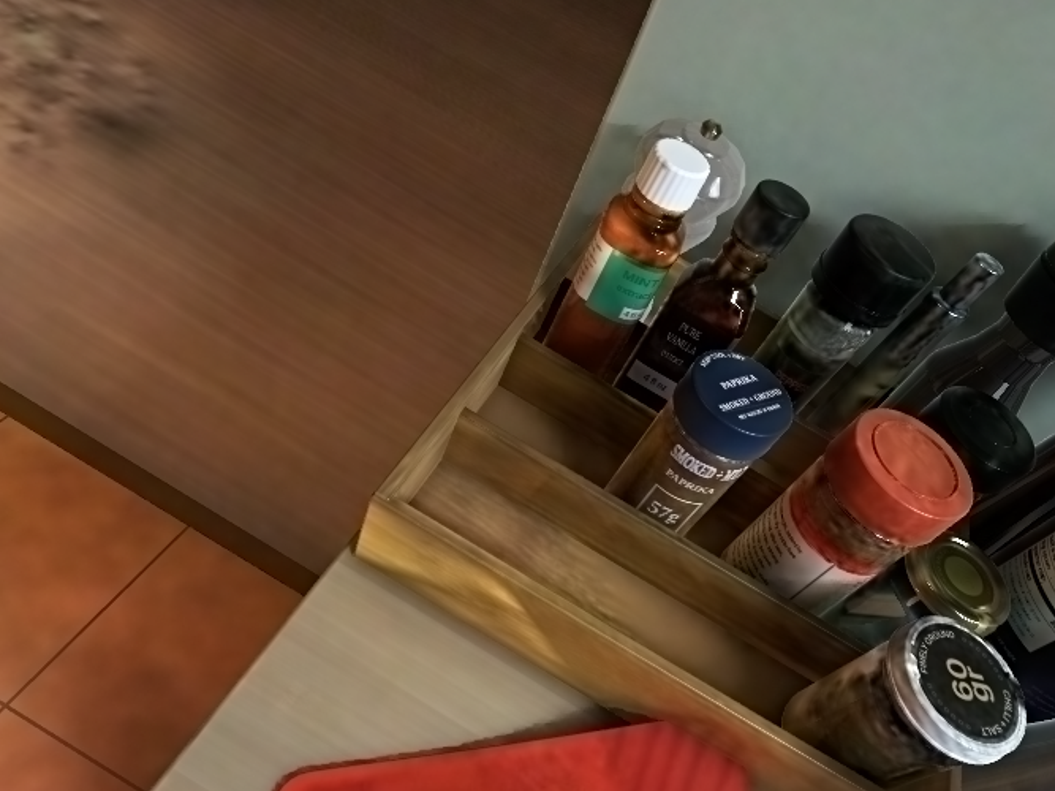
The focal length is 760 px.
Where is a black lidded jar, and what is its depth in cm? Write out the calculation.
Position in the image: (816, 329)
Edge pixels: (806, 283), (869, 337)
Size in pixels = sqrt((869 - 806)^2 + (337 - 283)^2) = 83 px
True size: about 4.3 cm
Depth = focal length * true size / size in pixels = 760 * 4.3 / 83 = 39.4 cm
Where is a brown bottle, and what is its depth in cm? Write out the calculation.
Position in the image: (609, 309)
Edge pixels: (594, 236), (667, 272)
Size in pixels = sqrt((667 - 594)^2 + (272 - 236)^2) = 81 px
True size: about 3.8 cm
Depth = focal length * true size / size in pixels = 760 * 3.8 / 81 = 35.7 cm
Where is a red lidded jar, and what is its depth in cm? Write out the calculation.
Position in the image: (791, 546)
Edge pixels: (772, 504), (854, 589)
Size in pixels = sqrt((854 - 772)^2 + (589 - 504)^2) = 118 px
True size: about 5.1 cm
Depth = focal length * true size / size in pixels = 760 * 5.1 / 118 = 32.8 cm
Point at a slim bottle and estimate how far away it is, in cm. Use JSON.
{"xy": [842, 405], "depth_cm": 42.5}
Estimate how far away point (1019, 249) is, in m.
0.402
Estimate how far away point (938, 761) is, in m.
0.287
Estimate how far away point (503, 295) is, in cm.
190.5
